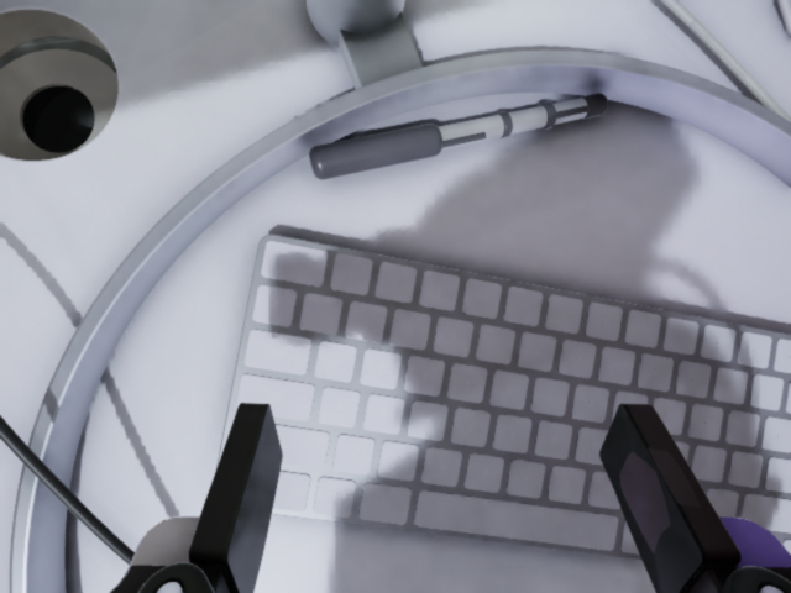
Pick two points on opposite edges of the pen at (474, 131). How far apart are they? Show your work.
Real size ≈ 13.9 cm
Endpoints: (310, 164), (608, 105)
Apparent size = √((608 - 310)² + (164 - 105)²) = 304 px
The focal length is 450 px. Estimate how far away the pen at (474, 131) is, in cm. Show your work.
Depth = focal length × real size / apparent size = 450 × 13.9 / 304 = 20.6 cm
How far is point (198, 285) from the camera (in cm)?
19.1
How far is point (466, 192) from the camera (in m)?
0.208
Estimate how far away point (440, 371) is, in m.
0.193
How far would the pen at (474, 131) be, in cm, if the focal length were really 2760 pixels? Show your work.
Depth = focal length × real size / apparent size = 2760 × 13.9 / 304 = 126.2 cm
